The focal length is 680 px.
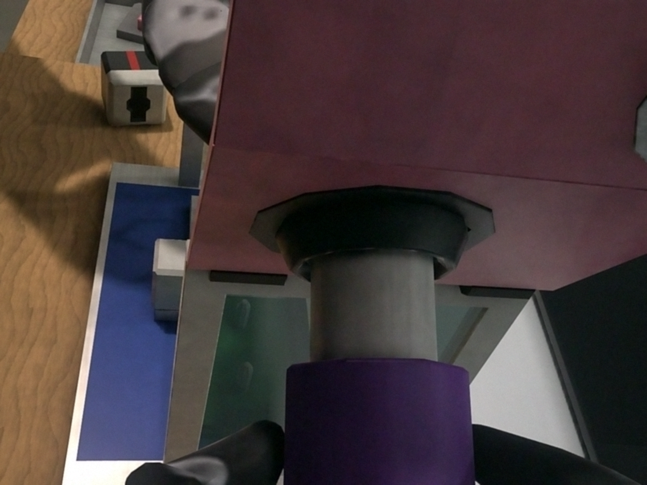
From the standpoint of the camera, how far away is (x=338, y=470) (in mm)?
111

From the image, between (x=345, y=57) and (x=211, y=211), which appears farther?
(x=211, y=211)

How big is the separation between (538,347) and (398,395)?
29.3 centimetres

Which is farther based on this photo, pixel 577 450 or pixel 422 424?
pixel 577 450

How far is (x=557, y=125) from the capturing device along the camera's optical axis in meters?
0.105

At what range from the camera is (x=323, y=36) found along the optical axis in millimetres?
88

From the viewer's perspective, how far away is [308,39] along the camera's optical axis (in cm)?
8.9

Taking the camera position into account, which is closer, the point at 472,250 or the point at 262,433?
the point at 262,433

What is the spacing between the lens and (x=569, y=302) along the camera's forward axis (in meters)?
0.393

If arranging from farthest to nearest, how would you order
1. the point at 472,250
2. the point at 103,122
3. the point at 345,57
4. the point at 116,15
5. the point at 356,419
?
the point at 116,15 → the point at 103,122 → the point at 472,250 → the point at 356,419 → the point at 345,57

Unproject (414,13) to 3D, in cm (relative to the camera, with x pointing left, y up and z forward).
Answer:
(-1.2, 2.9, 8.7)

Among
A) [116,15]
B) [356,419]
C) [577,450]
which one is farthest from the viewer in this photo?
[116,15]

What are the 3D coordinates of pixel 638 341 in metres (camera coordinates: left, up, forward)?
(-0.178, -0.056, 0.383)

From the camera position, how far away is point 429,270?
0.133 metres

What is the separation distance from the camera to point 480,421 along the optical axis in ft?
1.122

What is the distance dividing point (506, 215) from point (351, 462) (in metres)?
0.056

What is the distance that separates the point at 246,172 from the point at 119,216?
27.2 cm

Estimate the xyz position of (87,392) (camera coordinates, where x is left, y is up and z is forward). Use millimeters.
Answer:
(102, -65, 293)

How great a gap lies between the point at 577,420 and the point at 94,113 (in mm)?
340

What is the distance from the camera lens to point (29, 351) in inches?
12.34

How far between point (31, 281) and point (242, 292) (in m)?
0.194

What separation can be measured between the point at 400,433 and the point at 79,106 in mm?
387

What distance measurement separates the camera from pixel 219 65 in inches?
6.41
